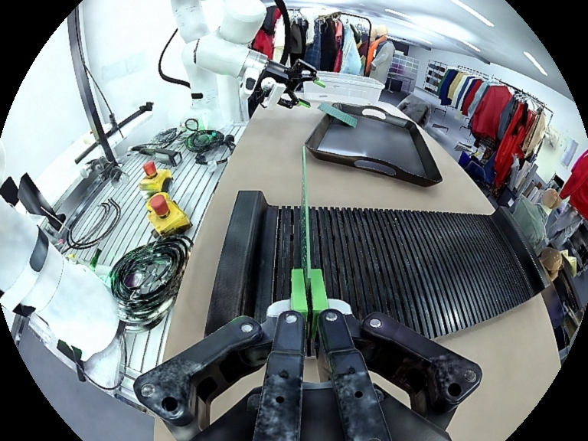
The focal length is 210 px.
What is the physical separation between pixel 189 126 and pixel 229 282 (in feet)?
2.694

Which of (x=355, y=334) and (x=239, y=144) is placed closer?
(x=355, y=334)

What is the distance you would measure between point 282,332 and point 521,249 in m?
0.403

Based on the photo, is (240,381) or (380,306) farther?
(380,306)

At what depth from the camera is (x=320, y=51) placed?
1.395m

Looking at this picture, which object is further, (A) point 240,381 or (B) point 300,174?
(B) point 300,174

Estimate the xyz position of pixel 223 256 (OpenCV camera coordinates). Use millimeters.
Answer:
(-65, 33, 185)

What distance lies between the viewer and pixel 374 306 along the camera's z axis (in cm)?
18.0

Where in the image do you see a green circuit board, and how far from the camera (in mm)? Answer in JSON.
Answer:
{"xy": [307, 230], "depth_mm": 115}

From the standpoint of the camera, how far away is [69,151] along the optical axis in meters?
0.631

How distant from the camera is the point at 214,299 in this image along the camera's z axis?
155mm

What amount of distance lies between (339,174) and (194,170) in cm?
47.6

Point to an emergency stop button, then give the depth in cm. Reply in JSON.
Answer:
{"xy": [151, 181], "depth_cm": 47.6}

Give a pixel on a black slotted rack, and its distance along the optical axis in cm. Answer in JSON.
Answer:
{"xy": [448, 252], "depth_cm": 22.4}

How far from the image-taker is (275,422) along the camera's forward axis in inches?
1.47

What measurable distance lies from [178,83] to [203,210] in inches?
23.09

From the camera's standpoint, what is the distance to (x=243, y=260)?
0.183 meters

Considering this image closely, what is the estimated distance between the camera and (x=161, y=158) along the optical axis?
0.633 meters

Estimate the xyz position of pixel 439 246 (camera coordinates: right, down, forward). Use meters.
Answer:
(0.189, 0.033, 0.227)

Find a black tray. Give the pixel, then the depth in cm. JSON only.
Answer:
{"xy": [349, 144], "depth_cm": 45.5}

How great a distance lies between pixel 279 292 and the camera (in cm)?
18.8
